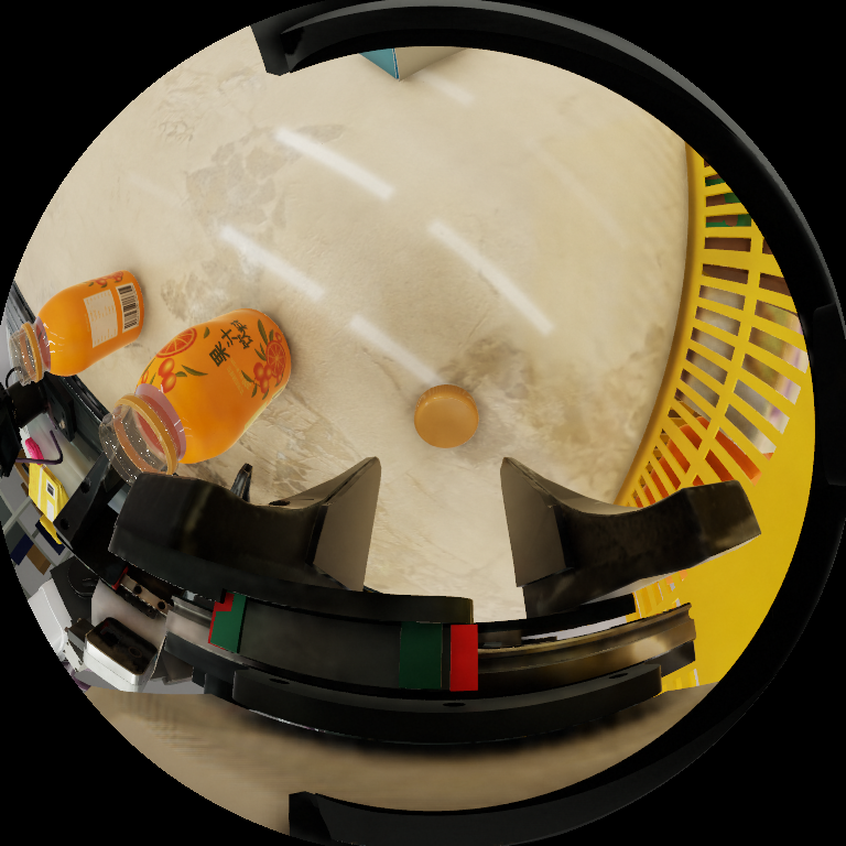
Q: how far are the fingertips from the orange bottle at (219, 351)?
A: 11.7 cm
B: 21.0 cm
A
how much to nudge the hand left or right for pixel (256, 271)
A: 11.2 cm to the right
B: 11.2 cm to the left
B
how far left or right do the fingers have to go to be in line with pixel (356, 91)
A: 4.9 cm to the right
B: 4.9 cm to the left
B
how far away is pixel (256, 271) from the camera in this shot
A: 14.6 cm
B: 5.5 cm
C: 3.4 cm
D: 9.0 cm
A
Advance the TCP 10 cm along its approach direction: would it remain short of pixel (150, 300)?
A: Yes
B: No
B
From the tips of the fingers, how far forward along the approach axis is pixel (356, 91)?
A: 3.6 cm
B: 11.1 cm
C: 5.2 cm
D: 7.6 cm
B
